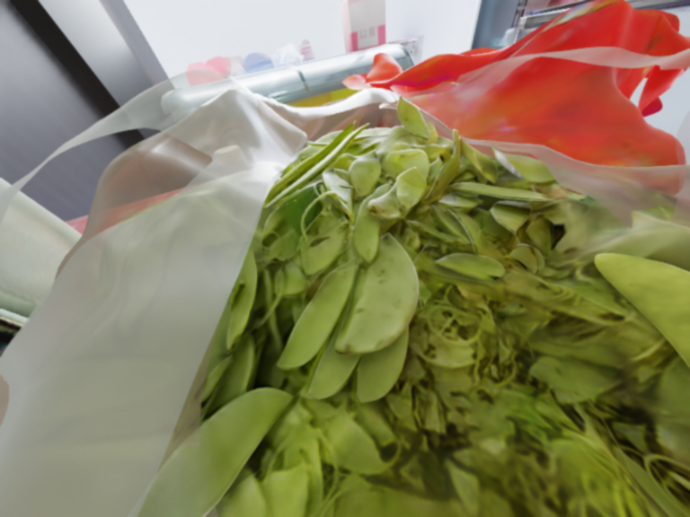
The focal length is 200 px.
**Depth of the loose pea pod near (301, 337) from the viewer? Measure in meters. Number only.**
0.100

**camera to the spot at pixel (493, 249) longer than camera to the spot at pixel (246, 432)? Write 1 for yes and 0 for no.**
1

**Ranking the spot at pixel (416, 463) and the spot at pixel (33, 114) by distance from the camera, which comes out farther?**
spot at pixel (33, 114)

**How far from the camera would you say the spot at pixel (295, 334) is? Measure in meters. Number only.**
0.103

